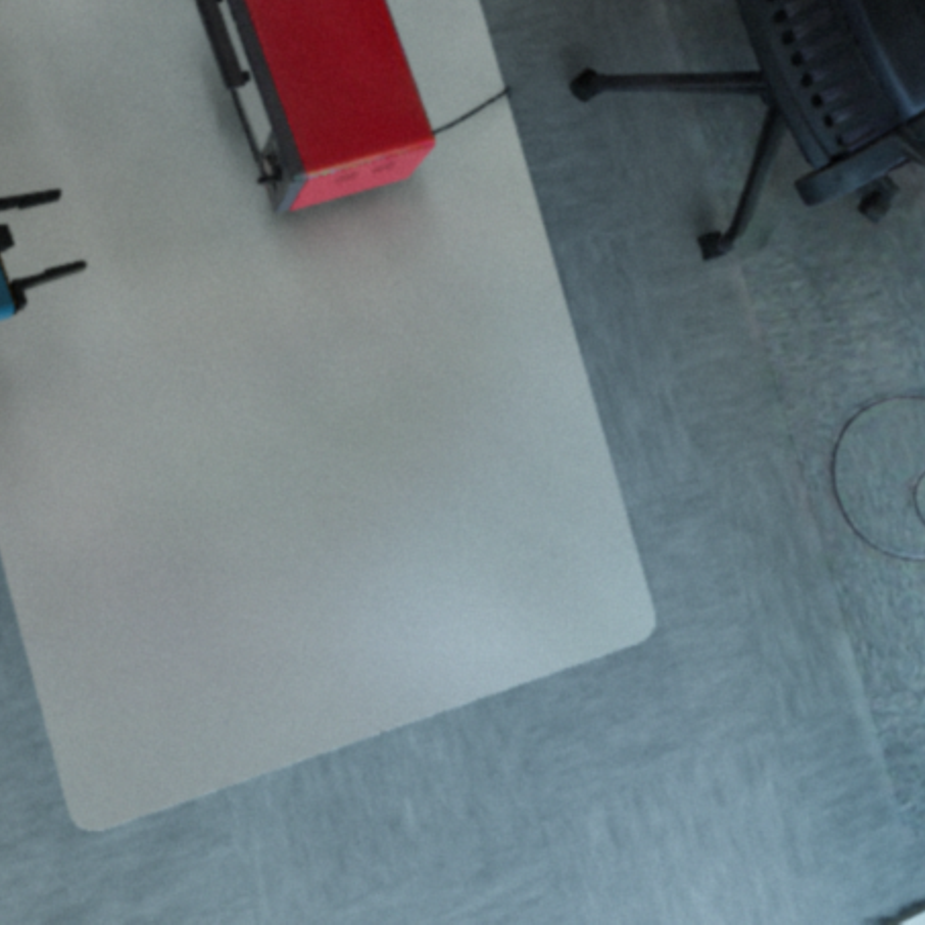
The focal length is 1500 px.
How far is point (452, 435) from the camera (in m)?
1.973
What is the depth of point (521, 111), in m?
2.852
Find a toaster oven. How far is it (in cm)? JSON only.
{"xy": [327, 115], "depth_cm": 177.0}
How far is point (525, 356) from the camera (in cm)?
202.5
